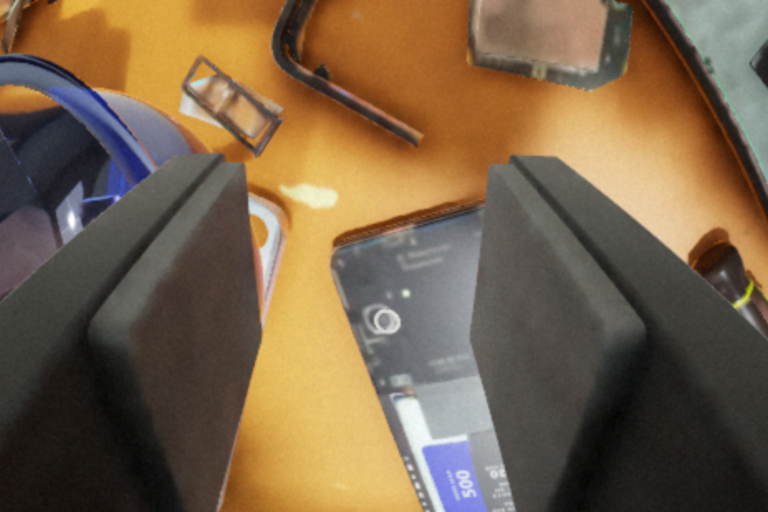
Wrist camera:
I want to know the distance between the gripper fingertips and the sim tray at x=211, y=101. Roughly is fine.
13 cm

Along the gripper's pointing direction, would the surface at x=393, y=249 lie beyond a 4 cm advance? Yes or no?
Yes

